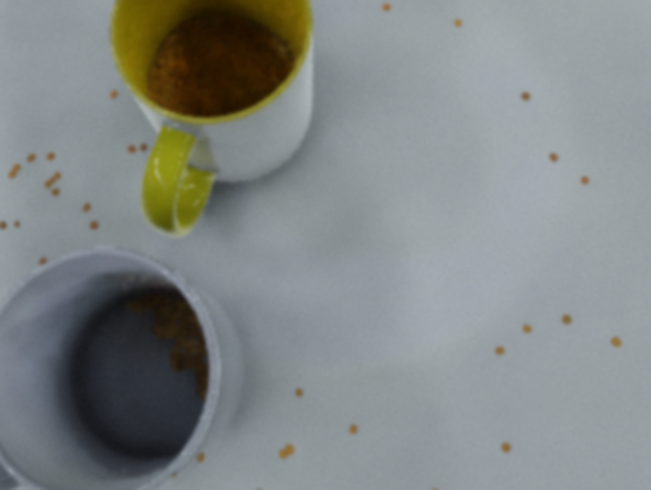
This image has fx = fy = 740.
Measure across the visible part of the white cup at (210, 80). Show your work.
Real size ≈ 7.2 cm
Opposite edges: (132, 95), (312, 61)
Apparent size = sqrt((312 - 132)^2 + (95 - 61)^2) = 183 px
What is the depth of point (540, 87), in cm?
36.9
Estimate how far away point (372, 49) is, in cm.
38.4
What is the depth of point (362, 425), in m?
0.339
